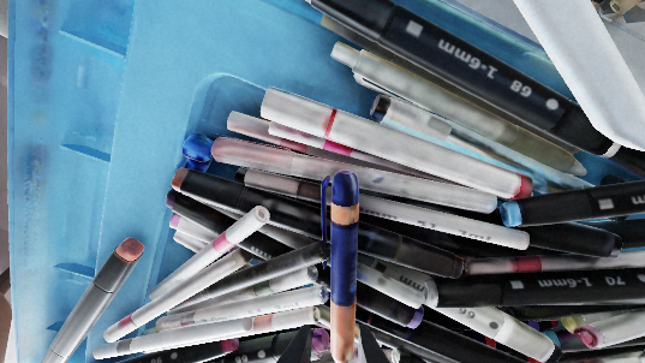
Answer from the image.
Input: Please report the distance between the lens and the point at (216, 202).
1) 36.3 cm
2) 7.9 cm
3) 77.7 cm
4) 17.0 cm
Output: 4) 17.0 cm
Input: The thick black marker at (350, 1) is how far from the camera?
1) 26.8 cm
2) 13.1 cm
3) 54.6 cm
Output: 2) 13.1 cm
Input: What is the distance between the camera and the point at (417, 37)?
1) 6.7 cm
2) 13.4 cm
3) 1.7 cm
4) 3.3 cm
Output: 2) 13.4 cm
